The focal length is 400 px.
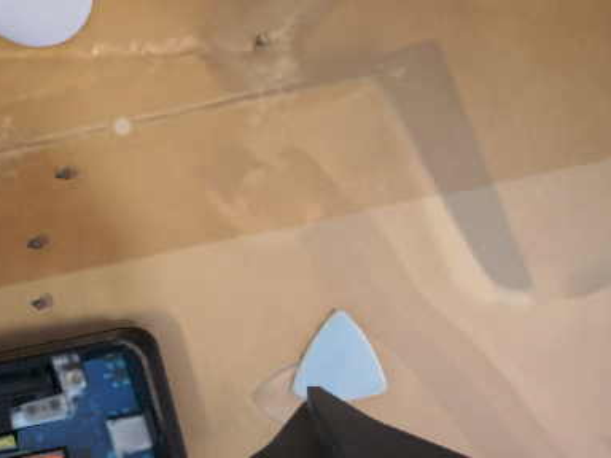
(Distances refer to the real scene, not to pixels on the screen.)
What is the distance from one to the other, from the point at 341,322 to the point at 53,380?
0.11m

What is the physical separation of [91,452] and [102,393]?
0.02 metres

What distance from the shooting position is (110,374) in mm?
140

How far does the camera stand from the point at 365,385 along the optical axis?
15.6 cm

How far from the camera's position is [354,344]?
153mm

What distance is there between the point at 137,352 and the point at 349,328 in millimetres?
77

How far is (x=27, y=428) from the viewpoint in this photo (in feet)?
0.47

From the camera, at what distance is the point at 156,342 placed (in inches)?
5.86

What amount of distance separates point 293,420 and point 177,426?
0.11 m

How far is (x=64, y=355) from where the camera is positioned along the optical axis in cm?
13.8

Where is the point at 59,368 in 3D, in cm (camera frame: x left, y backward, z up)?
(8.7, -13.9, -4.9)

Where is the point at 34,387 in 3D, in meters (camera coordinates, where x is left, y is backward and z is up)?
(0.097, -0.139, -0.056)

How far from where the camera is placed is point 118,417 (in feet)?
0.46

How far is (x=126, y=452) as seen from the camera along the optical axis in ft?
0.46
